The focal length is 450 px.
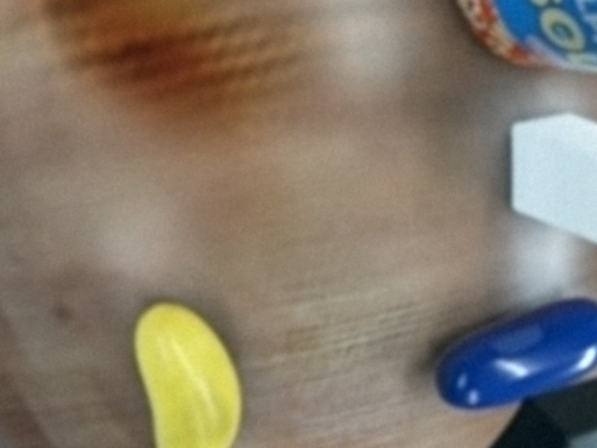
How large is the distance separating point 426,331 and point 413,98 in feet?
0.334

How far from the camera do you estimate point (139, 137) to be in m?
0.139

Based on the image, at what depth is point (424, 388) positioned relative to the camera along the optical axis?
0.209 metres

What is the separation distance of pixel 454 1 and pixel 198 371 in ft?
0.530

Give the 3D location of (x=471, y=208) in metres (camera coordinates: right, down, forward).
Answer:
(0.073, -0.006, 0.179)

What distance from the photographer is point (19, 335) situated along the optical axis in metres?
0.153

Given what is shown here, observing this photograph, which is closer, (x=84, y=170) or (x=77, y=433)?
(x=84, y=170)

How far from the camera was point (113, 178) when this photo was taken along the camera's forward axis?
14.2 centimetres

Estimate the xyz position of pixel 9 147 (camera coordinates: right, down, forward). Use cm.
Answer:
(-9.8, -2.7, 12.9)

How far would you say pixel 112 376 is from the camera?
0.169 meters

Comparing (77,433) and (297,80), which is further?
(77,433)

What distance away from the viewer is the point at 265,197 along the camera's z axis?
15.7 cm

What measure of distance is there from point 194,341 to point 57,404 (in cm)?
8.6

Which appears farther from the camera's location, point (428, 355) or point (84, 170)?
point (428, 355)

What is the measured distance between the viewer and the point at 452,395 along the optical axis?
0.573ft

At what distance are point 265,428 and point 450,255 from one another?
11.5 cm

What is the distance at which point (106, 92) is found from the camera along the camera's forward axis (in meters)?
0.132
